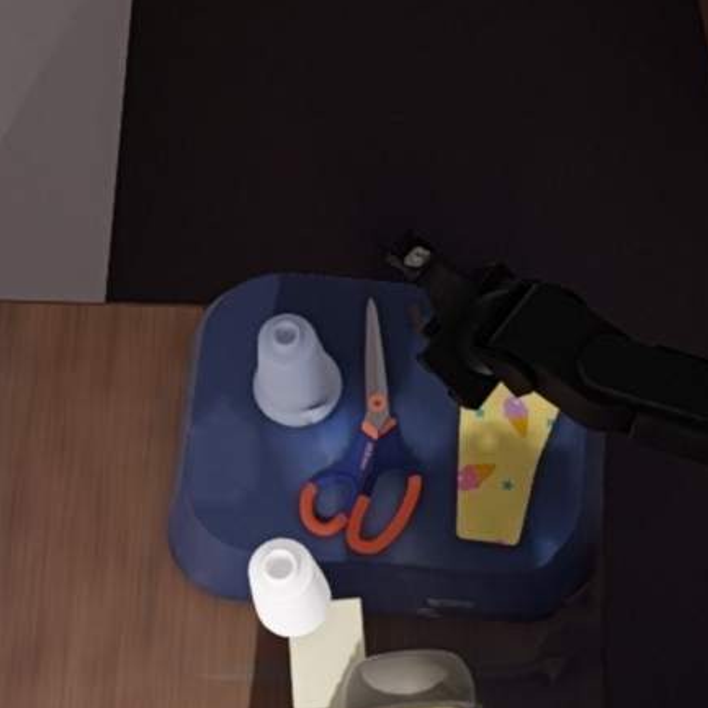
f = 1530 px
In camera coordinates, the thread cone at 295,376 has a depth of 121.1 centimetres.
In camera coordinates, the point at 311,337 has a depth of 120.1 centimetres.
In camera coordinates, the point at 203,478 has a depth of 126.9 centimetres.
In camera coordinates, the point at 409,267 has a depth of 115.1 centimetres.
